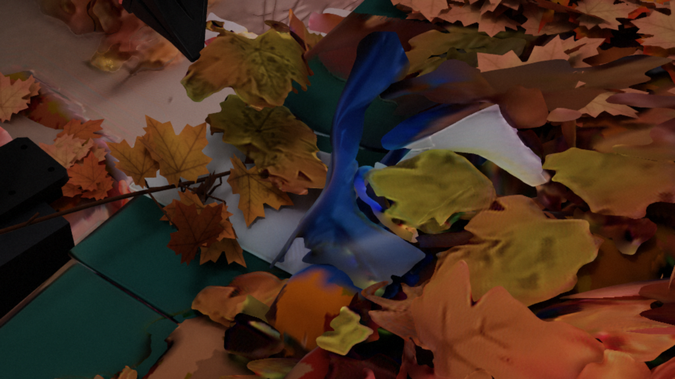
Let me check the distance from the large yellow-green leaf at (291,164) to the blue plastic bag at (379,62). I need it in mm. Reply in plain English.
~121 millimetres

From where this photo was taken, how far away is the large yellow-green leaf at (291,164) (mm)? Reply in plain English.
860 millimetres or so.

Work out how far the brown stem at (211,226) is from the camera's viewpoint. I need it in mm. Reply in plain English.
Looks like 764 millimetres.

